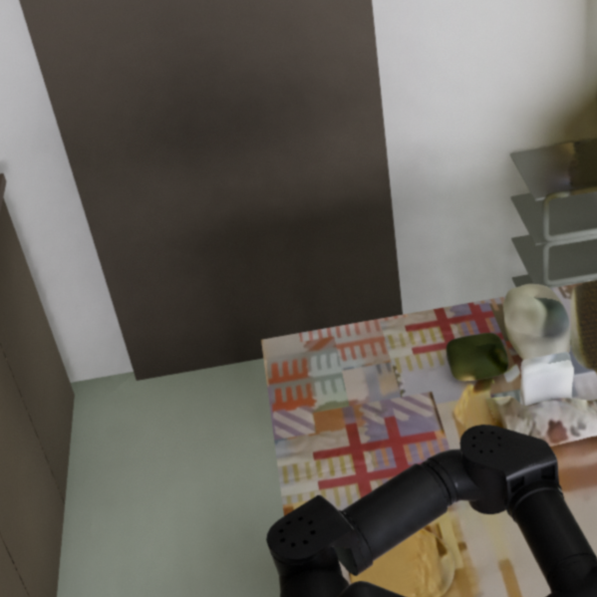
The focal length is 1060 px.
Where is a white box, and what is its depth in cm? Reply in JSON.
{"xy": [540, 370], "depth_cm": 223.9}
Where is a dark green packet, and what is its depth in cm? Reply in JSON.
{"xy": [489, 361], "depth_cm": 239.9}
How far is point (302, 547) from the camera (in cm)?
143.8
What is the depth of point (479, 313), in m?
2.625
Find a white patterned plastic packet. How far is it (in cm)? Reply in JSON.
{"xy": [574, 423], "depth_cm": 222.4}
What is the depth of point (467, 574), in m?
2.017
